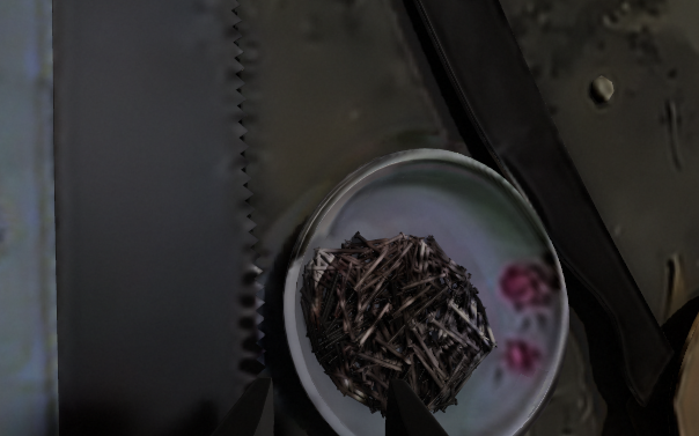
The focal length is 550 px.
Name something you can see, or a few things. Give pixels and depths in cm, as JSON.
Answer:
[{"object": "white bowl", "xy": [534, 339], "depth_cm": 20.1}]

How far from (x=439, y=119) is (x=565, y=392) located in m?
0.127

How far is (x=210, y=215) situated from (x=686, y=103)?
0.232 meters

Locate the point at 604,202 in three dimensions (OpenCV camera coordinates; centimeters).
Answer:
(11.3, -0.7, 24.4)

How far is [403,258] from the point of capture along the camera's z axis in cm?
19.7

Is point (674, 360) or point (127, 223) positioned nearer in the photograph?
point (127, 223)

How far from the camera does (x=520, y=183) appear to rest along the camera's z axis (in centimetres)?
20.9

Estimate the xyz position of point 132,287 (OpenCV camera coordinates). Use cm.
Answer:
(-6.4, 2.0, 15.9)

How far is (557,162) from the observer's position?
8.52 inches

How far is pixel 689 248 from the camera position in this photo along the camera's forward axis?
263 mm

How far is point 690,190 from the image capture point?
0.264 meters

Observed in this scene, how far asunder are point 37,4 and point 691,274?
288mm

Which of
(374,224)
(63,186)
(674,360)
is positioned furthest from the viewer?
(674,360)

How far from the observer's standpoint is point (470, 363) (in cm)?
20.3

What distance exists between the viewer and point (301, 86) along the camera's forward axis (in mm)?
192

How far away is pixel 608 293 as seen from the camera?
21.9cm

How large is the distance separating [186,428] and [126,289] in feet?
0.151

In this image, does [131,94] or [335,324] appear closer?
[131,94]
